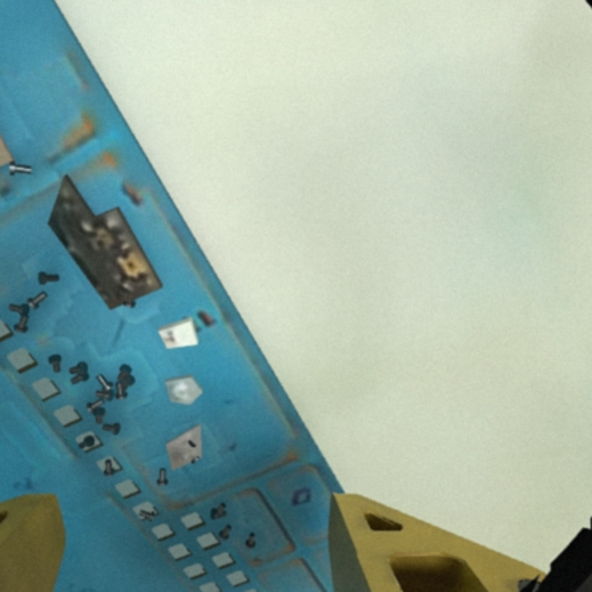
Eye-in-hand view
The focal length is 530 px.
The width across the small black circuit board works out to 0.5 inches.
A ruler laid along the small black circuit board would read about 1.1 inches.
